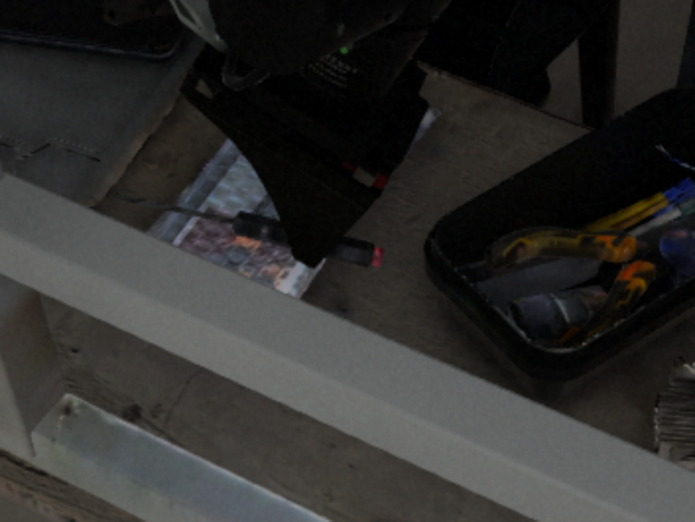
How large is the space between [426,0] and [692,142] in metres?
0.311

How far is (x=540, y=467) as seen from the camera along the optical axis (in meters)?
0.513

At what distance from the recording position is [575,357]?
32.48 inches

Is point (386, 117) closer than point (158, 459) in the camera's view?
No

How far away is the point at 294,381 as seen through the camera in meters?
0.547

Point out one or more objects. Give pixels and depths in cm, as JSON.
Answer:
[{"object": "yellow blue utility knife", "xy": [686, 190], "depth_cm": 94.2}, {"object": "dark screwdriver", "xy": [260, 231], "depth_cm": 82.2}]

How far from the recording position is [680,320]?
2.924 ft

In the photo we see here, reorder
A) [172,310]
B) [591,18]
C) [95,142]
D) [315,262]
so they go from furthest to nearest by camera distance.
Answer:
[591,18], [95,142], [315,262], [172,310]

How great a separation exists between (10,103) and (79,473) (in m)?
0.384

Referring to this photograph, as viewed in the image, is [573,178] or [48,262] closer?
[48,262]

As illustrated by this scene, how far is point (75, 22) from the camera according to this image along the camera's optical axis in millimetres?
1040

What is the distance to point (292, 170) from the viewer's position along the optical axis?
75.8 centimetres

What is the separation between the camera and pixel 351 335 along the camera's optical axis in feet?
1.797

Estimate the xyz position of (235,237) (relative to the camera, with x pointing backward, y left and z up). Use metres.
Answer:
(-0.903, 0.060, 0.013)

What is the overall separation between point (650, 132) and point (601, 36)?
2.326 feet

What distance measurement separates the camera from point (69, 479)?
690 millimetres

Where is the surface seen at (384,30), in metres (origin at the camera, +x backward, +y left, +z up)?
(-0.706, -0.016, 0.096)

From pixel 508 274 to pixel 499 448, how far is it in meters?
0.362
